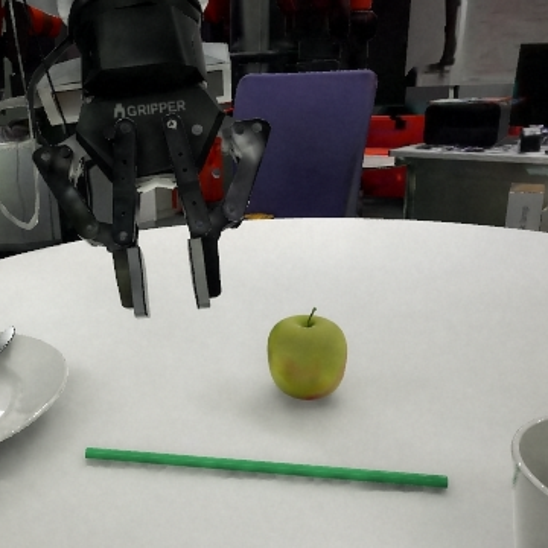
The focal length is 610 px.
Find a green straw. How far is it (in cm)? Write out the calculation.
Position in the image: (206, 463)
Edge pixels: (85, 453), (447, 482)
Size in pixels = sqrt((447 - 85)^2 + (482 - 453)^2) = 363 px
True size ≈ 24.9 cm
Distance = focal length * true size / size in pixels = 610 * 24.9 / 363 = 41.8 cm
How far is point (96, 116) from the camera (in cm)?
33.5
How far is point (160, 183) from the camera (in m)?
0.343
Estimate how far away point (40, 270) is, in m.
0.943
